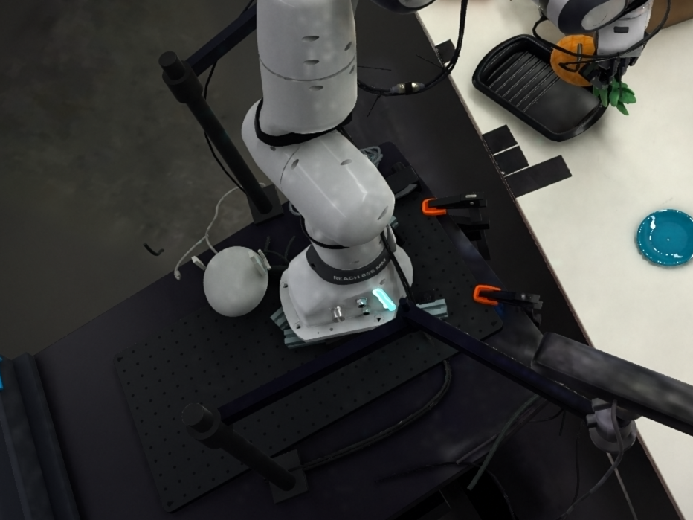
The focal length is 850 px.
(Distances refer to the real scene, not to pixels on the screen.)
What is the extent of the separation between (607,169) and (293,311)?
0.588 meters

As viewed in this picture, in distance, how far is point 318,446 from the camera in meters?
1.340

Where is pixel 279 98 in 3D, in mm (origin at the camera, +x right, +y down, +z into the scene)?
(-75, -181, 957)

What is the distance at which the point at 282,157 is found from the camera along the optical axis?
1.071m

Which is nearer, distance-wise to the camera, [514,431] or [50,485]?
[514,431]

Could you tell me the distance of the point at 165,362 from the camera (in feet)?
4.801

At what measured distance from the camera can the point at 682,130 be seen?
143.6 centimetres

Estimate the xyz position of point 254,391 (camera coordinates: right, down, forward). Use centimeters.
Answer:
(-11.1, 15.9, 103.6)

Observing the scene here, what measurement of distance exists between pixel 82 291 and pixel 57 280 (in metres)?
0.100

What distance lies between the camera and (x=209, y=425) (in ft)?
3.348

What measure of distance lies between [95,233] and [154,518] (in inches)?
57.33

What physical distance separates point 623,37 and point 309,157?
0.498m

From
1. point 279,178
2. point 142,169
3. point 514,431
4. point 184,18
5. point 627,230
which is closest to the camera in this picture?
point 279,178

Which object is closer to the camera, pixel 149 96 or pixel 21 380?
pixel 21 380

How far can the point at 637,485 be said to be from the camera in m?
1.919

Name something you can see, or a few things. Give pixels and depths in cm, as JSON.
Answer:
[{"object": "blue round dish", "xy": [670, 230], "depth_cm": 135.3}]

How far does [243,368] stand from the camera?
4.662 ft

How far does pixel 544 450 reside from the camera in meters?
2.008
